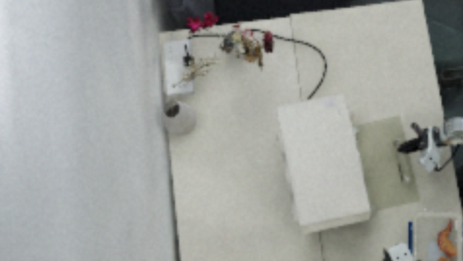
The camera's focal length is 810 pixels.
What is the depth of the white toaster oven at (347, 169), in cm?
204.1
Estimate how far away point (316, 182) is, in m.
1.998
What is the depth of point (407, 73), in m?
2.266
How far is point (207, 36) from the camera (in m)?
2.279
